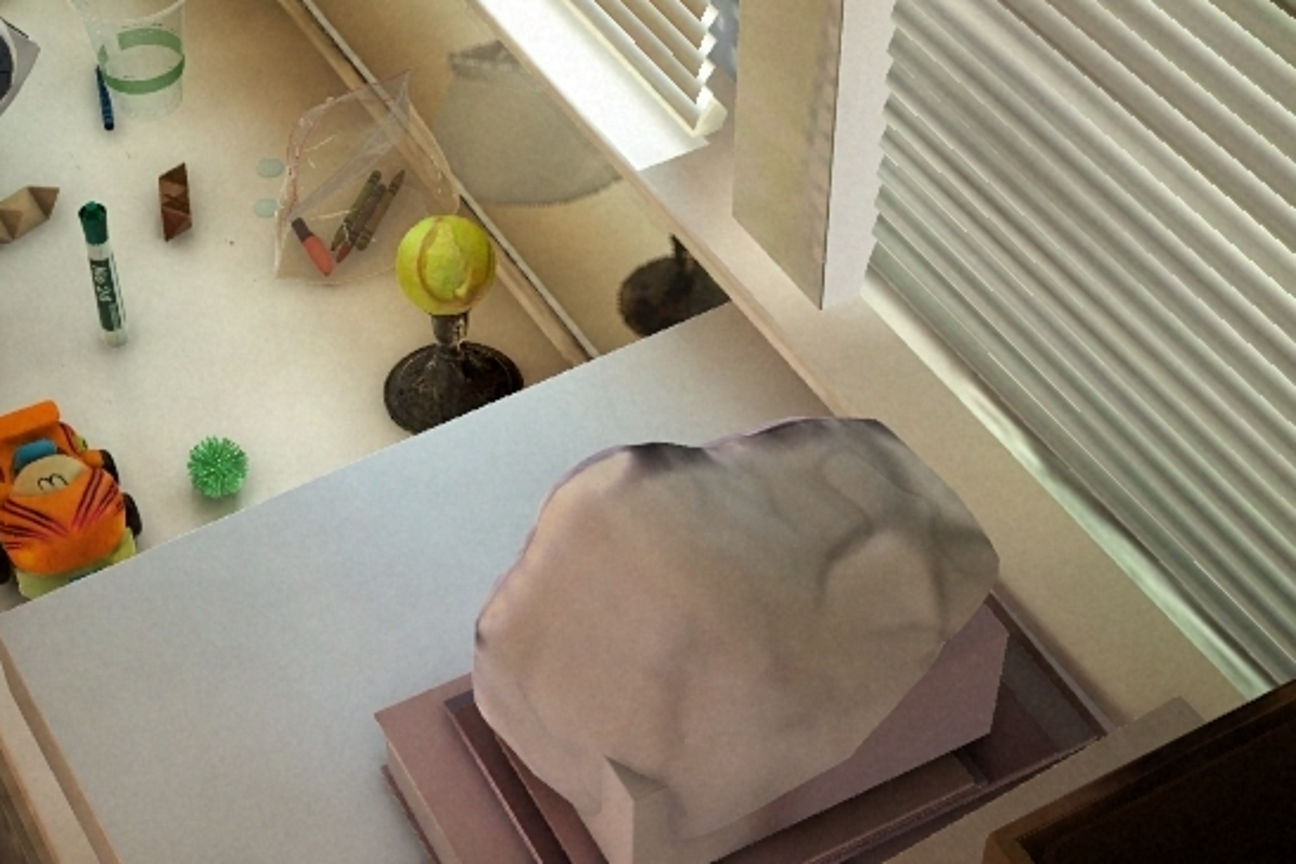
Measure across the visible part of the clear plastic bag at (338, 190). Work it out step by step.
Real size ≈ 12.6 cm
Opposite edges: (274, 215), (442, 151)
Apparent size = √((442 - 274)² + (215 - 151)²) = 180 px
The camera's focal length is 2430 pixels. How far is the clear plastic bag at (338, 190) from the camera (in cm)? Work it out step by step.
Depth = focal length · real size / apparent size = 2430 · 12.6 / 180 = 170.1 cm
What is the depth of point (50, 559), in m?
1.48
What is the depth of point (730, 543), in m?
0.97
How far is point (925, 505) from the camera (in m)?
1.02
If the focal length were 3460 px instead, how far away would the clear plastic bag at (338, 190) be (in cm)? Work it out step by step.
Depth = focal length · real size / apparent size = 3460 · 12.6 / 180 = 242.2 cm
